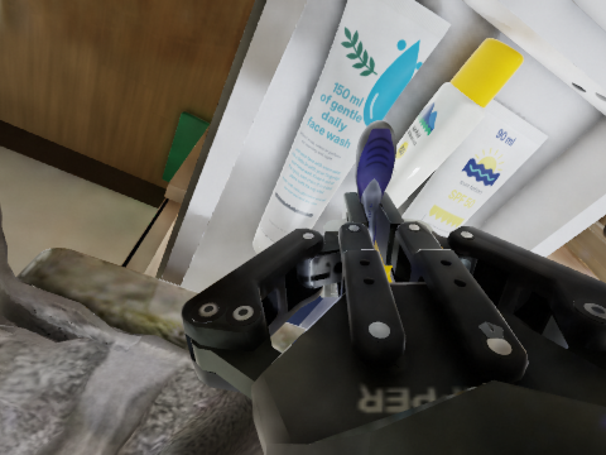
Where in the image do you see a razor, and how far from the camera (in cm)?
(369,181), 14.4 cm

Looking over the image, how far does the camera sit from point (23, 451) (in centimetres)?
17.2

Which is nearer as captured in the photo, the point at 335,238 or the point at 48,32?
the point at 335,238

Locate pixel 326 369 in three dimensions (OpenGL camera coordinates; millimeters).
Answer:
(5, -32, -71)

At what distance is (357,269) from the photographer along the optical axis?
9.3cm

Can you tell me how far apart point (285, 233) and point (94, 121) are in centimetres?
99.2

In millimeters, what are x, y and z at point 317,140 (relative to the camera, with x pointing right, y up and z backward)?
(10, 56, -204)

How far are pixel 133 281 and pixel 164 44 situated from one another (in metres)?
0.850

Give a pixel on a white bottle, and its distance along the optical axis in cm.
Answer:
[457, 119], 17.9 cm

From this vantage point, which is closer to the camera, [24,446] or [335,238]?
[335,238]

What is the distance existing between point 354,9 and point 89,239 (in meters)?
0.891

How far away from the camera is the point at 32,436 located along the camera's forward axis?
0.171 m

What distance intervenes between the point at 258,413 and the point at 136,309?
0.134 m

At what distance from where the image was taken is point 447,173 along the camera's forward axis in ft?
0.753

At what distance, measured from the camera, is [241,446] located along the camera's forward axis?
0.192 m

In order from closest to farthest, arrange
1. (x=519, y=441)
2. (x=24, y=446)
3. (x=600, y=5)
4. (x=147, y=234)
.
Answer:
(x=519, y=441) < (x=600, y=5) < (x=24, y=446) < (x=147, y=234)

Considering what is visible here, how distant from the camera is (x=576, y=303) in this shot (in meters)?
0.085

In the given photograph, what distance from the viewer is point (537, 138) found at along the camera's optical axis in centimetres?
22.4

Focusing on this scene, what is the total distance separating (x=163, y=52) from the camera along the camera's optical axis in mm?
834
